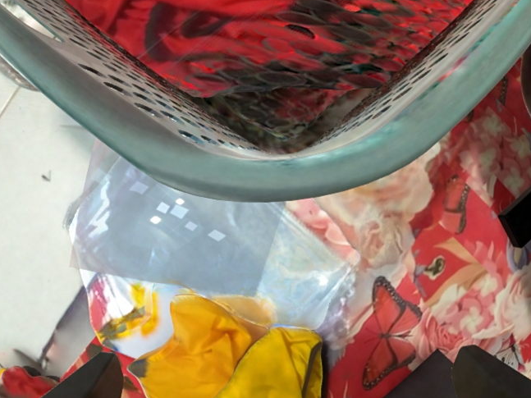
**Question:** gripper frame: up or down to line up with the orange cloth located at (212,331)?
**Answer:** down

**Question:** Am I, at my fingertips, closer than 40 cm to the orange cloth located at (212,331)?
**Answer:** yep

